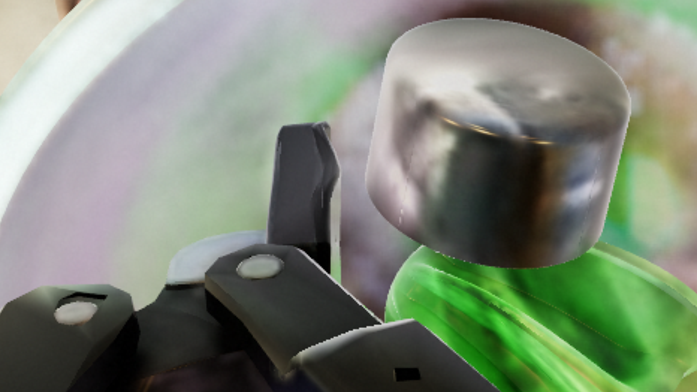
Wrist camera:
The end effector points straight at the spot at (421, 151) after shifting 1.6cm to the left and 0.9cm down.
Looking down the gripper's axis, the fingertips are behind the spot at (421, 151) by 1.8cm.
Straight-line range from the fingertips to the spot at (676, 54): 6.1cm.
